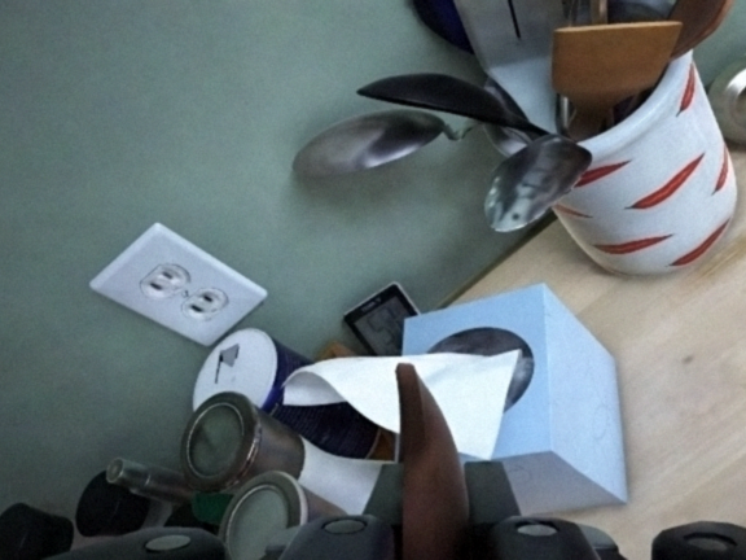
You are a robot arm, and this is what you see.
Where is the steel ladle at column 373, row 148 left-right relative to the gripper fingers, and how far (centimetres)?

4.7 centimetres to the left.

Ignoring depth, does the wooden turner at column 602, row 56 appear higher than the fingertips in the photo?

Yes.

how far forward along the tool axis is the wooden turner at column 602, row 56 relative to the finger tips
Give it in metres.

~0.243 metres.

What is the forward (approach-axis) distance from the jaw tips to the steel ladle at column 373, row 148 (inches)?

~12.6 inches.

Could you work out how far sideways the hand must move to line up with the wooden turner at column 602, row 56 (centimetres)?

8.1 centimetres to the right.

